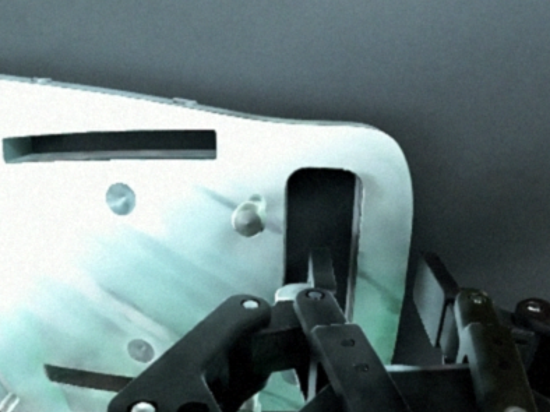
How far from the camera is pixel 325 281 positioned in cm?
13.4

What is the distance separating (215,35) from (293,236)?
0.090m

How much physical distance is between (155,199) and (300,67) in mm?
76

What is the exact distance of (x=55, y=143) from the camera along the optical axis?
179 millimetres

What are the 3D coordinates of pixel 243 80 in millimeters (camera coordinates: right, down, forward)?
(-13, -50, 168)

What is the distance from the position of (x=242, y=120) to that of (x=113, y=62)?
68 millimetres

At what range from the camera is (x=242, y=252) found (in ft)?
0.533

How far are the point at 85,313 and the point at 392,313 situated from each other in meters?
0.133

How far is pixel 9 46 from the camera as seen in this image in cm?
16.8

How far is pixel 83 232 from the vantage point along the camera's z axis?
0.165 m

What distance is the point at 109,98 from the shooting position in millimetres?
150

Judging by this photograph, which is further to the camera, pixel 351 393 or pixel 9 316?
pixel 9 316

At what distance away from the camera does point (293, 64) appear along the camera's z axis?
0.540ft

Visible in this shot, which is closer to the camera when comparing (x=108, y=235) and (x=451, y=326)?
(x=451, y=326)

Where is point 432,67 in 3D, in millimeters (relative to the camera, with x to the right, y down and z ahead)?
(63, -57, 160)

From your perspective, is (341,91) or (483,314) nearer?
(483,314)

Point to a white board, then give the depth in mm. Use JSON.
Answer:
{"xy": [63, 256], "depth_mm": 169}

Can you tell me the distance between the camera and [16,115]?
0.154m
